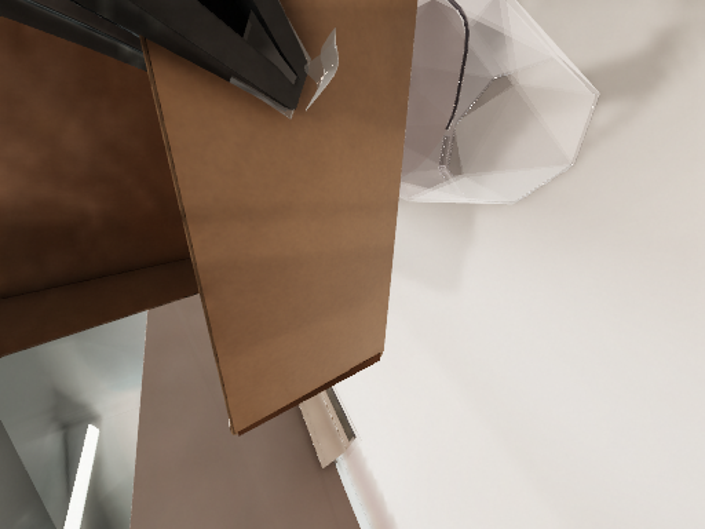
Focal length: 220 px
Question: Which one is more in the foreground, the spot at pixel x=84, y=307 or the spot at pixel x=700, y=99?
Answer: the spot at pixel x=700, y=99

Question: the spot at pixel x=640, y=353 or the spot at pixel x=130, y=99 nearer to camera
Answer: the spot at pixel x=640, y=353

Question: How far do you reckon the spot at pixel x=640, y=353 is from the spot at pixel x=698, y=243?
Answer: approximately 5.7 centimetres

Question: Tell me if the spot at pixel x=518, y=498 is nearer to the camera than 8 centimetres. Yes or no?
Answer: no

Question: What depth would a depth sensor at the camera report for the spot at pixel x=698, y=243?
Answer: approximately 9.1 centimetres

